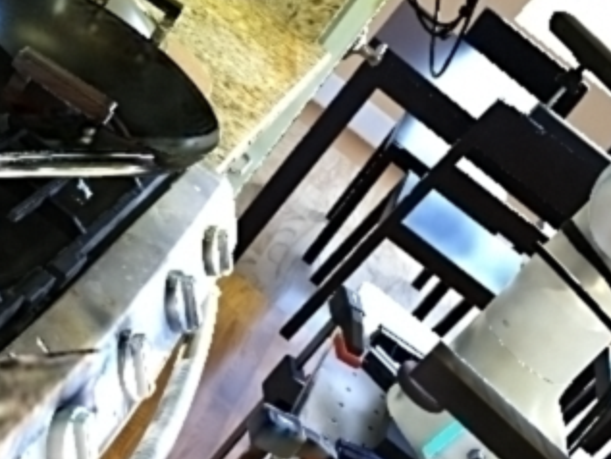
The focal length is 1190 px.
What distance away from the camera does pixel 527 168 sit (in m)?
2.923

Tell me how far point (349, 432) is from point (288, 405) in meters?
0.210

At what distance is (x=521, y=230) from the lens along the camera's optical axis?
2.978 metres

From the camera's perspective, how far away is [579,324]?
1137 millimetres

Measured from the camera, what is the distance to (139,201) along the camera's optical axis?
3.622 feet

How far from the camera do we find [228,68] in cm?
159.5

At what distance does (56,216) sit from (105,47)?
27.6 centimetres

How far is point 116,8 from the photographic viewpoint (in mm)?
1383

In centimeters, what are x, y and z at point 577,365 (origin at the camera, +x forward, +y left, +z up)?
(116.6, -26.1, -13.1)

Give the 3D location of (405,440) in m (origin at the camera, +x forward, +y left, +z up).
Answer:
(1.201, -0.100, -0.212)

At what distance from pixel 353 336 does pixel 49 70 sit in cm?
59.2

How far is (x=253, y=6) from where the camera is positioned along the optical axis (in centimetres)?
190.2

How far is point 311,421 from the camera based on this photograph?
47.67 inches

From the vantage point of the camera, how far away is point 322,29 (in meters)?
1.944

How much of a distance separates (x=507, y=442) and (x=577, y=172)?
2.271 m

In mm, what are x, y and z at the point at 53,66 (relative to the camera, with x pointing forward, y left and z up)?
(892, 192, 124)

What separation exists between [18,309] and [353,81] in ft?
7.470
